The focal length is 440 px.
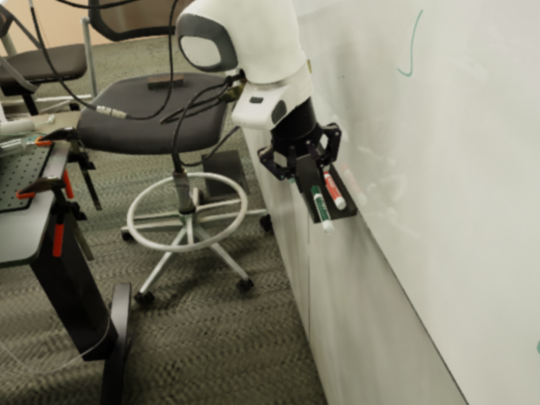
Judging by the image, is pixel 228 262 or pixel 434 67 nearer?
pixel 434 67

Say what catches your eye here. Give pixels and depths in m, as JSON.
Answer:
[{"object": "red marker", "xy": [330, 186], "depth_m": 0.835}, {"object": "office chair", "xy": [99, 127], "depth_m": 1.366}, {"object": "pen", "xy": [323, 216], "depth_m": 0.767}]

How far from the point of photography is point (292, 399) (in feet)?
4.744

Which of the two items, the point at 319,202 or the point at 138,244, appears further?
the point at 138,244

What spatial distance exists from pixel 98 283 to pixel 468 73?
5.954 ft

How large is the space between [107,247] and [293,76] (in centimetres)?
171.2

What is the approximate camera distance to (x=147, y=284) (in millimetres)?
1740

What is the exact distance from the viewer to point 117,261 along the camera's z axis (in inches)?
78.36

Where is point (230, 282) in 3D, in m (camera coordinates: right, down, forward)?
(-0.164, 0.336, 1.854)

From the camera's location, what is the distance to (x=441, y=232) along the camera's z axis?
0.490 m

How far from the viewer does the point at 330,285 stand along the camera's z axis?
3.617ft

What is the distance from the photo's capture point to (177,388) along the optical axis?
4.925 feet

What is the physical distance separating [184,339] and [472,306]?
137.2 centimetres

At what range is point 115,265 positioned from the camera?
6.470 feet

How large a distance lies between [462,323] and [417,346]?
15.9 cm

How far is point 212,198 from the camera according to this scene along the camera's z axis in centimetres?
230.4

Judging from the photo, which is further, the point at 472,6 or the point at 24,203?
the point at 24,203

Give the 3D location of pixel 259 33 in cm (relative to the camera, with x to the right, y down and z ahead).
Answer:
(-1.3, -20.6, 54.5)
